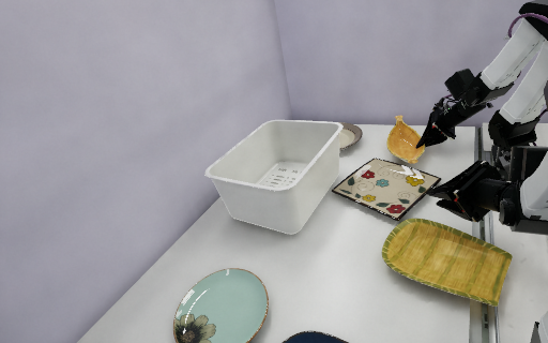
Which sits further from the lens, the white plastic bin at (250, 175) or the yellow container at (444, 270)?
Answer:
white plastic bin
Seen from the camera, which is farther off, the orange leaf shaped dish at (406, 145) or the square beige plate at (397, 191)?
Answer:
orange leaf shaped dish
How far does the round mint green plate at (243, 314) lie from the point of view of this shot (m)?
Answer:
0.606
